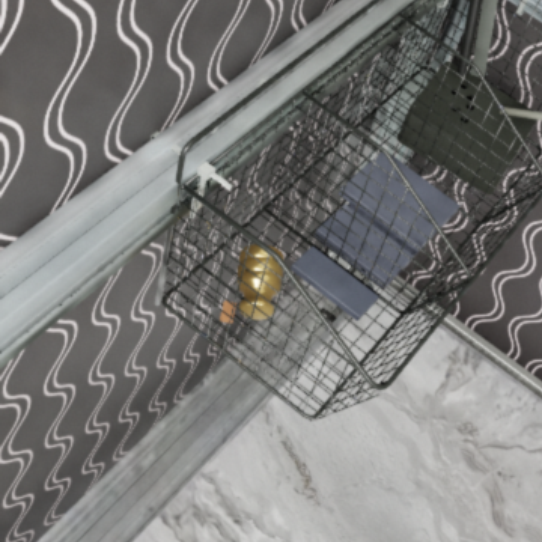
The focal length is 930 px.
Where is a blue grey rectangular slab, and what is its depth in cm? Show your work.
Location: (327, 279)
Edge pixels: (301, 257), (368, 308)
Apparent span = sqrt((368 - 301)^2 + (308 - 257)^2) = 84 px
True span: about 5.7 cm
Distance = focal length * true span / apparent span = 930 * 5.7 / 84 = 63.1 cm
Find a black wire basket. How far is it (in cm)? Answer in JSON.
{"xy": [208, 167], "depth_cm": 49.4}
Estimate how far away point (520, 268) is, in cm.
93.9
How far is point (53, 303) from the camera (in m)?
0.46
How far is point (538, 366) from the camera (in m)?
1.01
